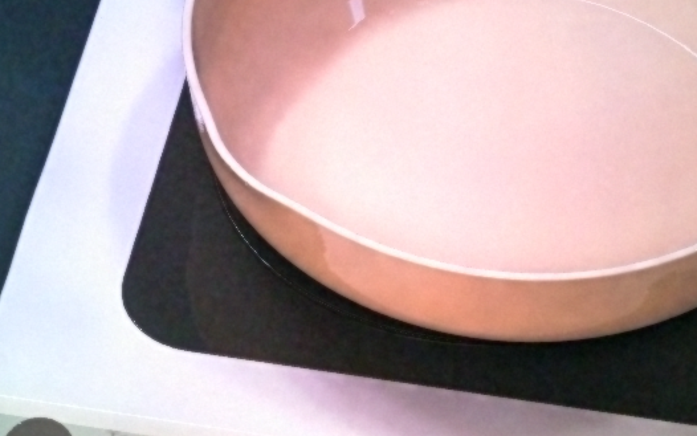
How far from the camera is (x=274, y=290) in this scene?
2.238 feet

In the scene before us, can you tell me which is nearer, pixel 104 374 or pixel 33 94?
pixel 104 374

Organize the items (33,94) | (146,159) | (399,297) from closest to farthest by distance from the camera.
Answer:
(399,297) → (146,159) → (33,94)

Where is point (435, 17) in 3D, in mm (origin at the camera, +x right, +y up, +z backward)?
(16, 36, -724)

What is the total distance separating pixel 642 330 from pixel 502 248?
0.093 feet

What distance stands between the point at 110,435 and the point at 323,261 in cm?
4.6

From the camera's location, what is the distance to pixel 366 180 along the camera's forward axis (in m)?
0.70

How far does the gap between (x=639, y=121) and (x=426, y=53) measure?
1.62 inches

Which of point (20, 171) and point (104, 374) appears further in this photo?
point (20, 171)

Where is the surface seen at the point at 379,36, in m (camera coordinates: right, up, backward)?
(0.006, 0.033, -0.721)

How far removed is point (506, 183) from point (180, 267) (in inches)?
2.34

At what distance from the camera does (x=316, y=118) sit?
706 mm

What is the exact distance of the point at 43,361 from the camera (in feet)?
2.20

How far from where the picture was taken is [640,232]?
68.8 centimetres

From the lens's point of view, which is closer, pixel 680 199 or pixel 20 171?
pixel 680 199

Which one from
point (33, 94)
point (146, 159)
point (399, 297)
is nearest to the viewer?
point (399, 297)

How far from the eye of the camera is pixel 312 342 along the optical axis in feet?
2.21

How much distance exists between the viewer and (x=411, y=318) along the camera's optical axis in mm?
659

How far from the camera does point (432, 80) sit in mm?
714

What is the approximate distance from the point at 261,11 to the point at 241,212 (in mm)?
55

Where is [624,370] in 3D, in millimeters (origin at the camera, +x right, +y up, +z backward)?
(47, -26, -671)

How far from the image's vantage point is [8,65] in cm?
76.6
